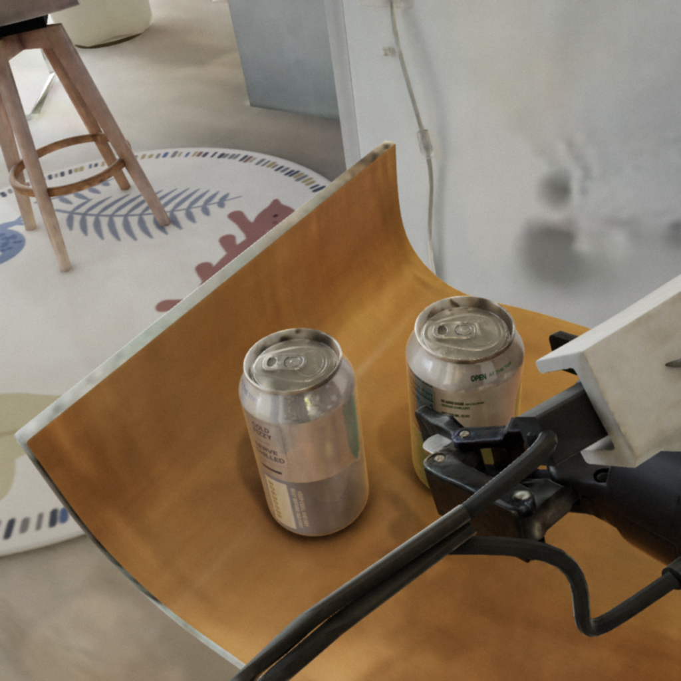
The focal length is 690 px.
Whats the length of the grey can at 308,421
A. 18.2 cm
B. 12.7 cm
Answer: B
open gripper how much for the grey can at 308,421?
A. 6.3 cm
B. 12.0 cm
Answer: A
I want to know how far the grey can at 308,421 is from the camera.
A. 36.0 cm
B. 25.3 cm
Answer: A
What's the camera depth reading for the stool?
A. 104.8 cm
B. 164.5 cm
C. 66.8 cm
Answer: B
